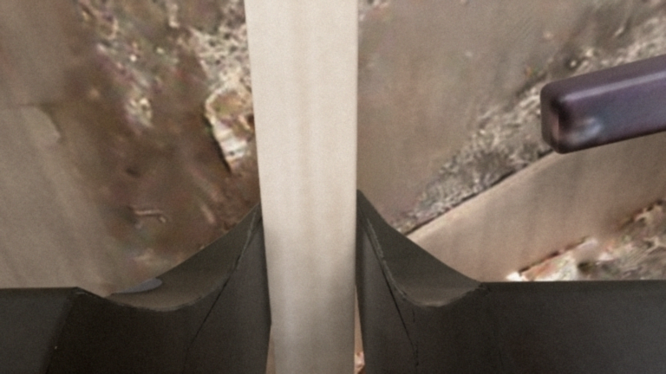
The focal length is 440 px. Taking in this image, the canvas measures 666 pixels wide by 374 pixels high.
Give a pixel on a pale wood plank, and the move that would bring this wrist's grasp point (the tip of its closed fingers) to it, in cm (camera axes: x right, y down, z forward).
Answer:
(305, 103), offset (0.0, -1.9, -4.4)

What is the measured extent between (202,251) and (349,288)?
0.04 metres

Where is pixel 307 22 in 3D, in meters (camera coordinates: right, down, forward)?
(-0.005, -0.035, 0.093)

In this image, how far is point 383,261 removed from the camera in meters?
0.09

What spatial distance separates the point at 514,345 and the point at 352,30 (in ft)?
0.25

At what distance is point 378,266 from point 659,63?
6.53 inches

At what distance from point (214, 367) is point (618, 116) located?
18.4 centimetres

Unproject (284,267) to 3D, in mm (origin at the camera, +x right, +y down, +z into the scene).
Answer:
(-13, 21, 118)

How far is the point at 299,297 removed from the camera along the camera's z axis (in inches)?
4.81

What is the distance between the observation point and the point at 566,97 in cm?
17.9

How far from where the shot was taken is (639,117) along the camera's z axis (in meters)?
0.18

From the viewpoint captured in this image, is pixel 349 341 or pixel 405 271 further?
pixel 349 341

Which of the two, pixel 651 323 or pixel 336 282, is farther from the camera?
pixel 336 282

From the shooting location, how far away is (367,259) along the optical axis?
10.6 cm

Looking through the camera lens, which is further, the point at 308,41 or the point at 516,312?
the point at 308,41

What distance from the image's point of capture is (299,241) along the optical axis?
0.377 feet

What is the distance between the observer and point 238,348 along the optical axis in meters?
0.09

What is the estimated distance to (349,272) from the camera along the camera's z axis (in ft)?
0.39
